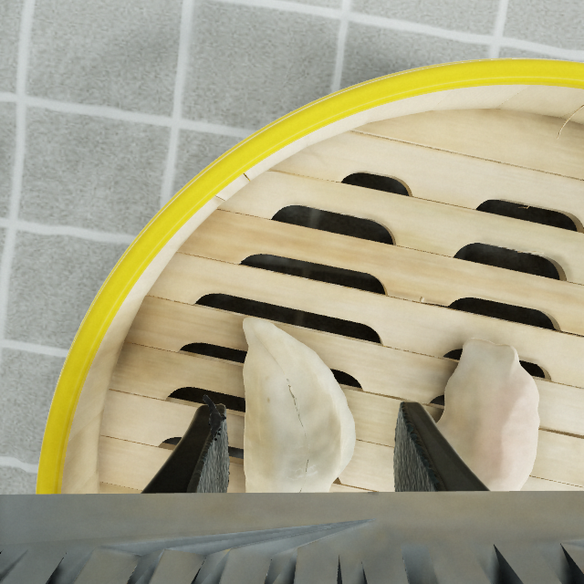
Vertically, in the tool's frame, how far is it from the tool tip's line to the spot at x=51, y=2? Give it in centimetres.
Answer:
8.8 centimetres up.
Vertically, in the tool's frame, how far is it from the tool tip's line to the spot at x=538, y=222? Give it in centimetres.
Answer:
2.7 centimetres up.
Vertically, in the tool's frame, how far is it from the tool tip's line to the spot at x=358, y=313? Give it in centimetres.
Answer:
1.4 centimetres up.
Determine if the spot at x=51, y=2 is positioned left of the end effector.
Answer:
Yes.
Sideways distance, fingertips to the spot at x=358, y=313? Give it in centimetres.
Answer:
1.4 centimetres to the right.
